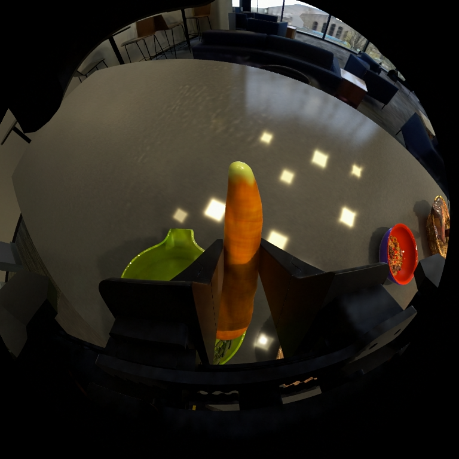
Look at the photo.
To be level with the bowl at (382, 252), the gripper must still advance 10.6 centimetres.
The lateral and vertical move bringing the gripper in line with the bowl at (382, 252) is 31.9 centimetres right and 9.6 centimetres down.
